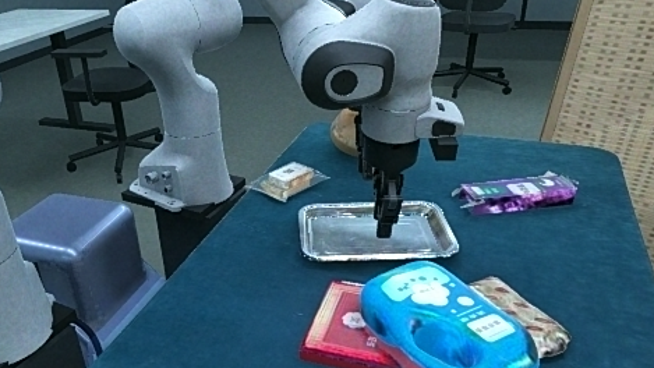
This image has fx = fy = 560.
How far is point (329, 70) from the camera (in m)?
0.65
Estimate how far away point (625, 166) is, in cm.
140.2
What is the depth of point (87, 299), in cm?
101.3
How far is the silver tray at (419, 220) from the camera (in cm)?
96.9
